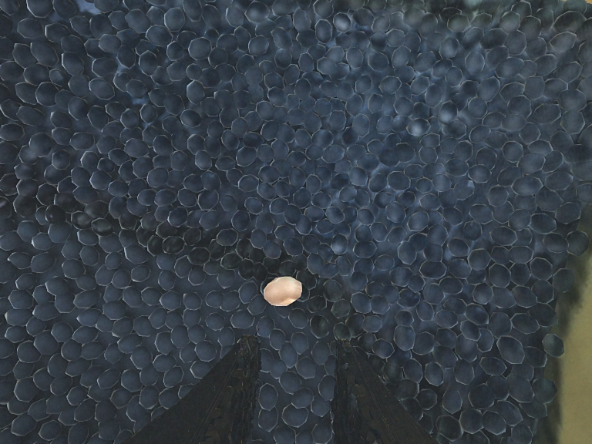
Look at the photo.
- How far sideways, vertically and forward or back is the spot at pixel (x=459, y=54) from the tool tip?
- 6.4 cm right, 8.1 cm up and 8.7 cm forward, gripper frame.
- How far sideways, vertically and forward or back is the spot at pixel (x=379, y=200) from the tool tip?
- 3.3 cm right, 2.4 cm up and 6.7 cm forward, gripper frame.
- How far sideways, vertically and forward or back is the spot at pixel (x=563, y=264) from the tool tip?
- 9.9 cm right, 0.7 cm up and 4.3 cm forward, gripper frame.
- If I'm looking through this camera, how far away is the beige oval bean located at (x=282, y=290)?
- I'd estimate 13.1 cm.
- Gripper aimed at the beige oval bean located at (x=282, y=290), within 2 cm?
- yes
